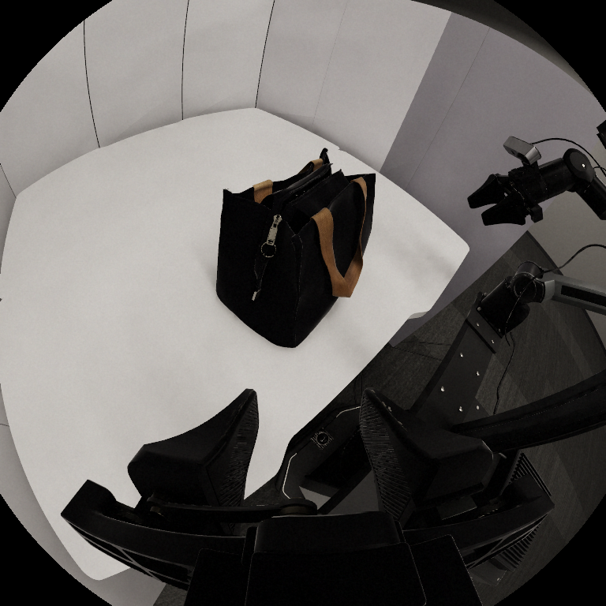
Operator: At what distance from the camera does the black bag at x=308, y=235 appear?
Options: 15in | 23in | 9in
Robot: 9in
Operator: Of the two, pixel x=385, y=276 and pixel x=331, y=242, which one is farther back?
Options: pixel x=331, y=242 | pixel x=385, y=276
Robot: pixel x=385, y=276
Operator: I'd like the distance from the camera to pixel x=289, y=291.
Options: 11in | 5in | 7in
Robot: 11in
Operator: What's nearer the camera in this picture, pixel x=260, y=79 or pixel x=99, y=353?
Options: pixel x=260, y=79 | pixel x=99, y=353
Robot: pixel x=99, y=353
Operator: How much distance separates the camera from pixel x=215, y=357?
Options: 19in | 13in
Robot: 13in
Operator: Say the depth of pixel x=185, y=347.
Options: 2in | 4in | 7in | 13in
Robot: 13in
